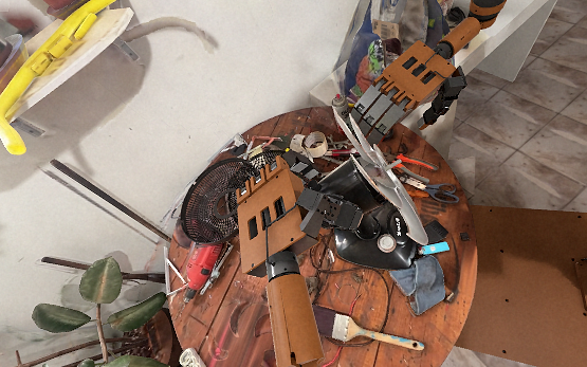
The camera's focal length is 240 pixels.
Nearer to camera: the yellow curved tube at pixel column 84, row 14, or the silver fan blade at pixel column 388, row 186?
Answer: the silver fan blade
Estimate the distance that separates the yellow curved tube at pixel column 84, row 14 and the wooden paint brush at pixel column 325, row 322.
Answer: 886 millimeters
Compute the depth of the red electric drill at pixel column 200, row 274 in camera coordinates.
Answer: 802 millimeters
Please tell me the depth of the wooden paint brush at pixel column 325, row 322 as seen from the camera.
Answer: 650 millimeters
Measure how far the red electric drill at pixel column 200, row 274 and the black small brush at pixel column 440, row 233 are from each other.
Answer: 744 millimeters
Depth-wise, the black small brush at pixel column 440, row 233 or the spot at pixel column 200, row 274: which comes first?
Answer: the black small brush at pixel column 440, row 233
I'd like the distance from the camera to the spot at pixel column 269, row 184.
Answer: 392 millimeters
